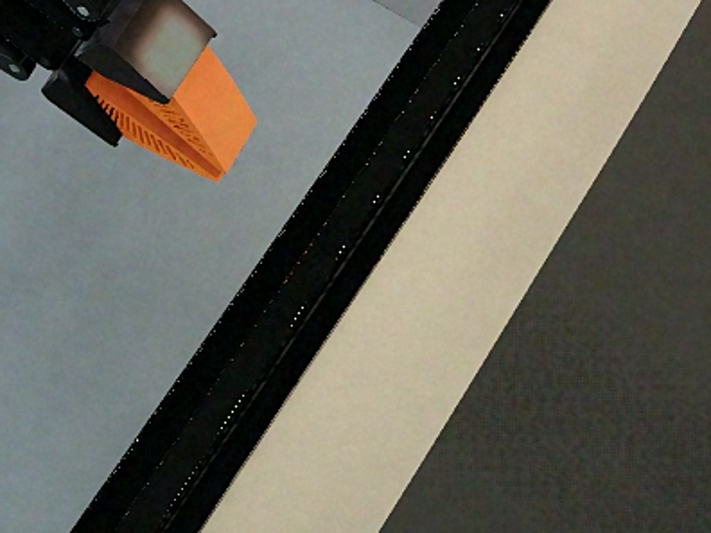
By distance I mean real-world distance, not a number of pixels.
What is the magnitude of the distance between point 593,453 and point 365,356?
82mm

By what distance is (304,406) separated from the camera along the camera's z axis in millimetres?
579

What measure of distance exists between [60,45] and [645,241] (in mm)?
219

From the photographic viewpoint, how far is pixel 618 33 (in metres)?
0.656

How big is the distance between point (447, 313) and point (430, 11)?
1111 millimetres

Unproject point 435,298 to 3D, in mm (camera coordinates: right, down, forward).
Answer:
(27, 11, 600)

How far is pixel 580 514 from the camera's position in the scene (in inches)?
22.27

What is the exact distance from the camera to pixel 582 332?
59.6 cm

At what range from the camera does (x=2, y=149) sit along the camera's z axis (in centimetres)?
158.5

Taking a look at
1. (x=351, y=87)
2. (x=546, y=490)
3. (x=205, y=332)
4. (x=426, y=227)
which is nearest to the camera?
(x=546, y=490)

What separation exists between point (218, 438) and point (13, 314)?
38.10 inches

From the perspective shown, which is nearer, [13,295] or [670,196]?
[670,196]

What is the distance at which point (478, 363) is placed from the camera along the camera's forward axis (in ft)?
1.932

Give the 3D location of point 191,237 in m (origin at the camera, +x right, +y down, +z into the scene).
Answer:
(-0.146, -0.025, 1.551)

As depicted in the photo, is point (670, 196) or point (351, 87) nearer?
point (670, 196)

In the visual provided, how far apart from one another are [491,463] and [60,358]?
965 millimetres

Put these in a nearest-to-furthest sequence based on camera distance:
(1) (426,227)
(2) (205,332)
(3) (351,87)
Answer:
(1) (426,227) → (2) (205,332) → (3) (351,87)

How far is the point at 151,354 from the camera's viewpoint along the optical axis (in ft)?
4.907

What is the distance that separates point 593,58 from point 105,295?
0.928 m

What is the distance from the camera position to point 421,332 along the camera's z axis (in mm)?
593

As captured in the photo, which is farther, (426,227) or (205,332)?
(205,332)

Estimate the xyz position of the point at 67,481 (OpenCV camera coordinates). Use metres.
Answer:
(-0.237, 0.177, 1.438)

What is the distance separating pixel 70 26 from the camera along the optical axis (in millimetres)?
591
